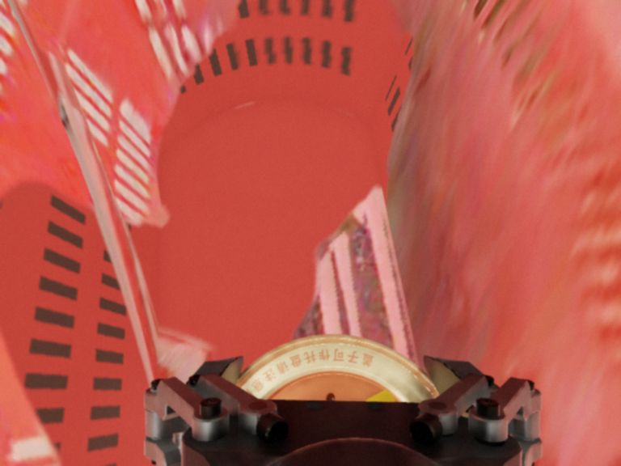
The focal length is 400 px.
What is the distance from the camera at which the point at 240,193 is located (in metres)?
0.41

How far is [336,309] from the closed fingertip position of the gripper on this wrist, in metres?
0.14

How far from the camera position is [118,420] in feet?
0.93

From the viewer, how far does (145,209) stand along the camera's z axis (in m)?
0.37

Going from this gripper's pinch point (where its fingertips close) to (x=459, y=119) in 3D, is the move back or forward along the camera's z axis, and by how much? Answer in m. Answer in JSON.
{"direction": "forward", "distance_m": 0.034}

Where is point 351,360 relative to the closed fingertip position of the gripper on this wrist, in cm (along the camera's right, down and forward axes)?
(0.9, -0.3, -1.7)

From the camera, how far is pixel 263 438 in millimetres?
108

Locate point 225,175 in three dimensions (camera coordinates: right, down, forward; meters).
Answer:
(-0.088, -0.059, 0.419)

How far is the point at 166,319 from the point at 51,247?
0.14m

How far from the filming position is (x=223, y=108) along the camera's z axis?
1.462ft

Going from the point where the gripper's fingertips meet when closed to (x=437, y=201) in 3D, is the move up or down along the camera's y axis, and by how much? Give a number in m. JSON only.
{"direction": "up", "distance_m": 0.093}

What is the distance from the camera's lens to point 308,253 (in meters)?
0.39

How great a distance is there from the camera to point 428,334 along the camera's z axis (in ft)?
1.06

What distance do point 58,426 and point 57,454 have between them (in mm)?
14

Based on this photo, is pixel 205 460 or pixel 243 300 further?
pixel 243 300

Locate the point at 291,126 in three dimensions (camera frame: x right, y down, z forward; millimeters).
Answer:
(-21, -116, 442)

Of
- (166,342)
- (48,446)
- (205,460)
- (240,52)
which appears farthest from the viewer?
(240,52)

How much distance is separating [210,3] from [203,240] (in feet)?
0.68

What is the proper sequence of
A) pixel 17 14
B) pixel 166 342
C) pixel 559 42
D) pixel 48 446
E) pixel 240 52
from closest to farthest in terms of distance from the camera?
pixel 559 42, pixel 48 446, pixel 17 14, pixel 166 342, pixel 240 52

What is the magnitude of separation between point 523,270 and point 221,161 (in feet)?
1.02

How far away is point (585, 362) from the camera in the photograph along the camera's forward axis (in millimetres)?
174

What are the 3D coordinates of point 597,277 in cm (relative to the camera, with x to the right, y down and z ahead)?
(11.8, 1.8, 16.6)

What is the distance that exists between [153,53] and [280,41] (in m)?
0.12

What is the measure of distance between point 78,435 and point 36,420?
0.116 ft

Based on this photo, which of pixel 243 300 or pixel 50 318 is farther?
pixel 243 300

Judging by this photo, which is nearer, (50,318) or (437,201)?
(50,318)

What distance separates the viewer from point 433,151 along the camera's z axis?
0.30 metres
